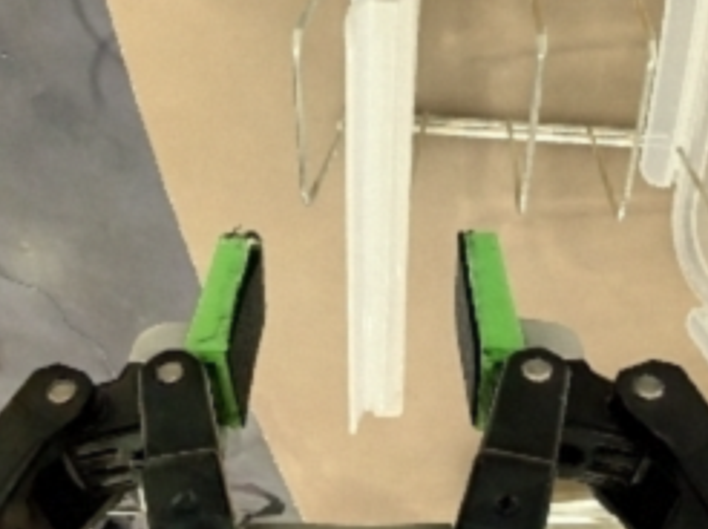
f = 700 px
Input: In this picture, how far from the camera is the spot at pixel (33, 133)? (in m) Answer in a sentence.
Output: Measured from the camera, the spot at pixel (33, 133) is 1.480 meters away.
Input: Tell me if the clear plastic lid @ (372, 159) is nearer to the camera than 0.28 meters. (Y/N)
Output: Y
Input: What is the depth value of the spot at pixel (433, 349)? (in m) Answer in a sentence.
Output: The z-distance from the camera to the spot at pixel (433, 349) is 0.409 meters.
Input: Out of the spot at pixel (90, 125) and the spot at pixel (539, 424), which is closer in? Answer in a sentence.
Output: Looking at the spot at pixel (90, 125) and the spot at pixel (539, 424), the camera sits closer to the spot at pixel (539, 424).
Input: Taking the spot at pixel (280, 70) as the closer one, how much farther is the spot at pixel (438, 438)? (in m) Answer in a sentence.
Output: The camera's distance to the spot at pixel (438, 438) is greater than its distance to the spot at pixel (280, 70) by 0.149 meters.
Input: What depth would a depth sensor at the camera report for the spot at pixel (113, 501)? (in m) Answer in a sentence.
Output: In this image, the depth of the spot at pixel (113, 501) is roughly 0.122 meters.
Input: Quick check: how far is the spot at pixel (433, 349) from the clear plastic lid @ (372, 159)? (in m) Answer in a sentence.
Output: Measured point to point, the spot at pixel (433, 349) and the clear plastic lid @ (372, 159) are 0.271 meters apart.
